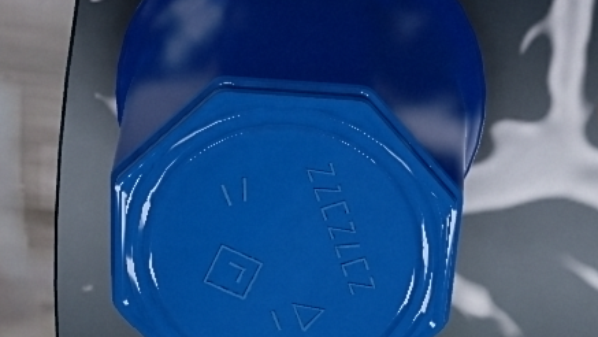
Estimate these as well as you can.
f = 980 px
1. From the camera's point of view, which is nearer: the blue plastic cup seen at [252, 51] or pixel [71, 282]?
The blue plastic cup seen at [252, 51]
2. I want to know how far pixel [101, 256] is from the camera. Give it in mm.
215 millimetres
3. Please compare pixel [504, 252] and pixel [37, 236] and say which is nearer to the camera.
Pixel [504, 252]
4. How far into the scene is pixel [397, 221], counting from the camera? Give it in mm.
127 millimetres
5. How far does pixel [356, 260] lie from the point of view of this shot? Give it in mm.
129 millimetres
